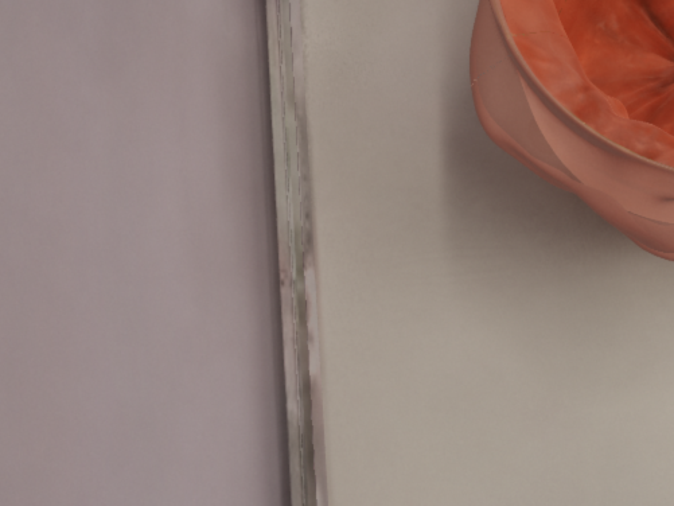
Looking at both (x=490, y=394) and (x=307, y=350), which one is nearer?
(x=490, y=394)

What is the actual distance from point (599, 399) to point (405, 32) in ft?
0.95

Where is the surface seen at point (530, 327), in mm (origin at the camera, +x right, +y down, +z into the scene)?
(131, 51, 634)

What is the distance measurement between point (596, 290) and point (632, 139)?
0.800ft

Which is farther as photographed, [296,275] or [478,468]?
[296,275]

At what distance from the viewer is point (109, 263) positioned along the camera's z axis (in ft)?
1.48

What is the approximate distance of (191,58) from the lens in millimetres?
583

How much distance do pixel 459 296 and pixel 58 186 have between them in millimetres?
323

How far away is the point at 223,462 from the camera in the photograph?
0.58 m

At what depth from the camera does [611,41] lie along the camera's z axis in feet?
2.05

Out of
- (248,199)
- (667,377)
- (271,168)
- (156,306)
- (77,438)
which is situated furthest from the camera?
(271,168)

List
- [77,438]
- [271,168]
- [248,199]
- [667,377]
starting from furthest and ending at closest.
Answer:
[271,168] → [248,199] → [667,377] → [77,438]

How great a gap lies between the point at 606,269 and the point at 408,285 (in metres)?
0.13

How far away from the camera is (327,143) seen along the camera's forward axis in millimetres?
682

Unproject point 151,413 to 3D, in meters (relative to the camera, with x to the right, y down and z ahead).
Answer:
(-0.097, 0.084, 0.481)

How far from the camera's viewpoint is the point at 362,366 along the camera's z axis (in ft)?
2.16

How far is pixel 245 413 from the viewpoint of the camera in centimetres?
62.4

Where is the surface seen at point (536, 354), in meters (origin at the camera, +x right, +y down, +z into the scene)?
(0.134, 0.069, 0.632)

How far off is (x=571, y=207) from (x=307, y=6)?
0.808 ft

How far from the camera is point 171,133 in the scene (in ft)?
1.77

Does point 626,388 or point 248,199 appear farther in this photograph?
point 248,199

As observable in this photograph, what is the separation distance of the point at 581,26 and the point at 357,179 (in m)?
0.18

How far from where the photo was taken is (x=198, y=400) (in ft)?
1.79
